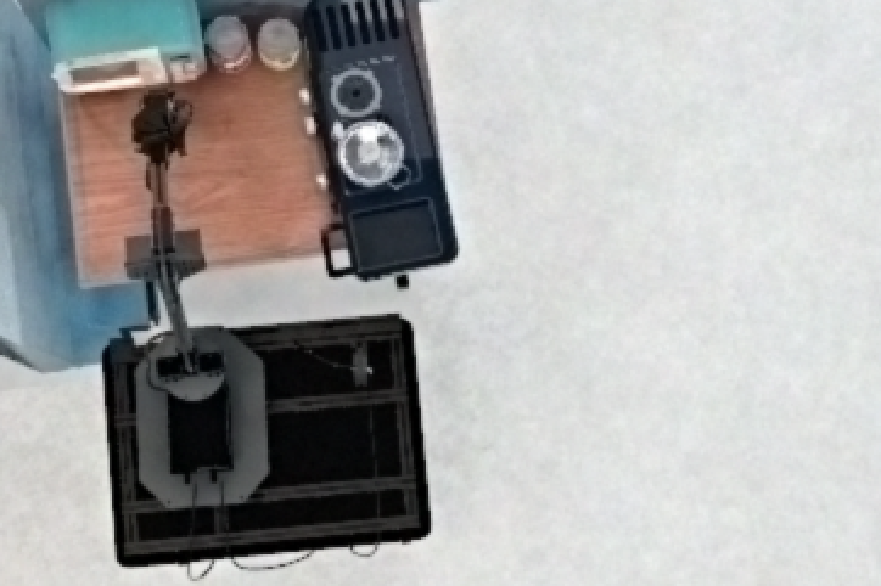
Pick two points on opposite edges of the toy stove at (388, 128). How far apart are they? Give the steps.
True span ≈ 17.8 cm
Opposite edges: (321, 142), (433, 120)
Span in the image = √((433 - 321)² + (142 - 120)²) = 114 px
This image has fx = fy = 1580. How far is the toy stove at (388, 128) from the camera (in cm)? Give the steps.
Depth = focal length · true span / span in the image = 1580 · 17.8 / 114 = 246.7 cm
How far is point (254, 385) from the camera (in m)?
2.466
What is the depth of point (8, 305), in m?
2.386
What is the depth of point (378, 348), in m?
2.542
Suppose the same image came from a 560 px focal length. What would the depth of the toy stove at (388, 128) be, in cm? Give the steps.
Depth = focal length · true span / span in the image = 560 · 17.8 / 114 = 87.4 cm
